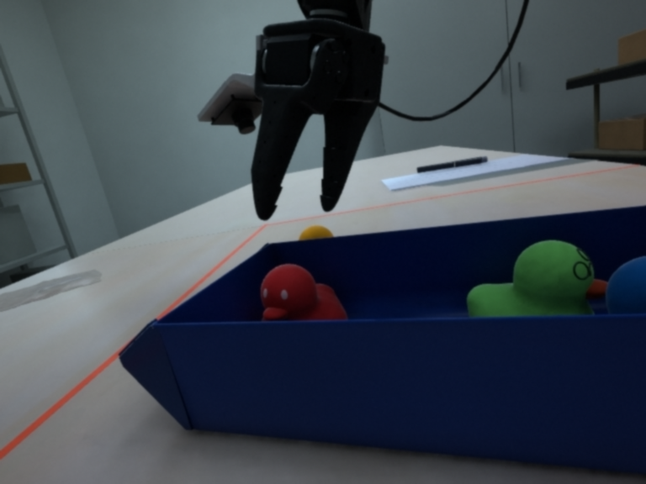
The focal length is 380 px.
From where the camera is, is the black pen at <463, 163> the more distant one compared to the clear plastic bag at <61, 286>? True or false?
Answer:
True
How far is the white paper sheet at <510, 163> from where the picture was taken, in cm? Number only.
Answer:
69.1
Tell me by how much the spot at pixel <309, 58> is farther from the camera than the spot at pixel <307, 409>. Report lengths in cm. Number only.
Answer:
5.1
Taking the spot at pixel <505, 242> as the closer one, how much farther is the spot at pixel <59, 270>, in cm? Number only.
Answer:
33.4
